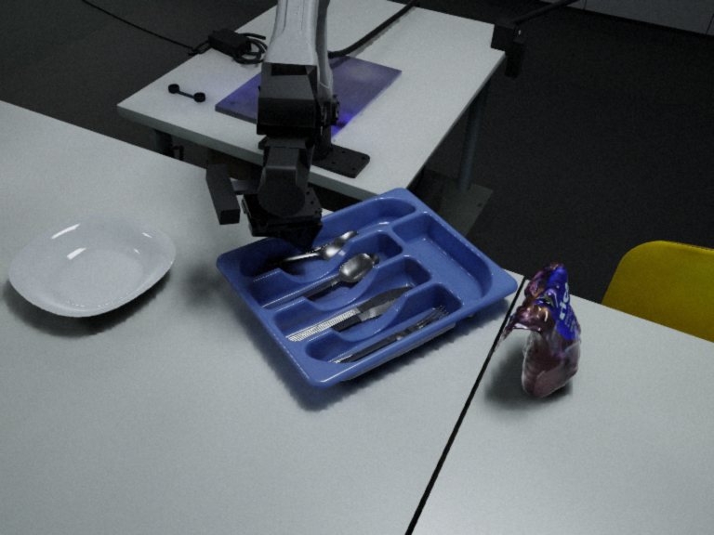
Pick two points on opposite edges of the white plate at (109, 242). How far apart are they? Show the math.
Physical size ≈ 21.2 cm
Edge pixels: (24, 297), (159, 230)
Size in pixels = √((159 - 24)² + (297 - 230)²) = 151 px
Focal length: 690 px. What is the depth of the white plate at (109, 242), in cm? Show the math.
Depth = focal length · physical size / size in pixels = 690 · 21.2 / 151 = 96.9 cm
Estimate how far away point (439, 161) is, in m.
2.63
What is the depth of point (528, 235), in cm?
231.5
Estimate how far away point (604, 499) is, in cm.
78.5
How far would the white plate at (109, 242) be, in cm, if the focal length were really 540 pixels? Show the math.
Depth = focal length · physical size / size in pixels = 540 · 21.2 / 151 = 75.8 cm
